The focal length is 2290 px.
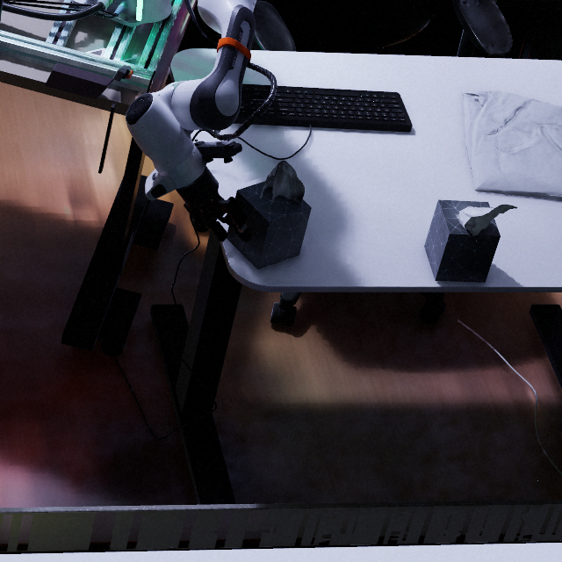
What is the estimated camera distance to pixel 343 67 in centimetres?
510.2

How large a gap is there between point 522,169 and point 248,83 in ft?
2.048

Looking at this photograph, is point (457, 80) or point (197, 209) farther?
point (457, 80)

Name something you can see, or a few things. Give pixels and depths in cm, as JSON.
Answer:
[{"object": "folded cloth", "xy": [501, 158], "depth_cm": 491.6}, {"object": "tissue box", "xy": [471, 258], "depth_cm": 456.3}, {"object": "keyboard", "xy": [344, 117], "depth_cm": 492.3}]

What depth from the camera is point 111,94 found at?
4850mm

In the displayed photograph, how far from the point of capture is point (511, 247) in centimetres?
472.0

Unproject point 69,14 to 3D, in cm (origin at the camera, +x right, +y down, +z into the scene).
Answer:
(-45.1, -56.9, 488.8)

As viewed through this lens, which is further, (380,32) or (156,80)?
(380,32)

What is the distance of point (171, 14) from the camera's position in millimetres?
5061

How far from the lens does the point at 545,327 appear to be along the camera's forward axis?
566.8cm

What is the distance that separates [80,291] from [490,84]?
3.516 feet

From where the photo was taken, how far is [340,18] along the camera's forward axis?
5.598m

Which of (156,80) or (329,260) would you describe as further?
(156,80)

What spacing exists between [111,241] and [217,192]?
1.028 m

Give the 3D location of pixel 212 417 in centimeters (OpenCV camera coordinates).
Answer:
(-15.7, 31.0, 519.5)

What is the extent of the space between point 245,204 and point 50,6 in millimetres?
765

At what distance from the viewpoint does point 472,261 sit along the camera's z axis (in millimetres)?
4568

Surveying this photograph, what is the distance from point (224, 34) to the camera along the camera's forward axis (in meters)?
4.374
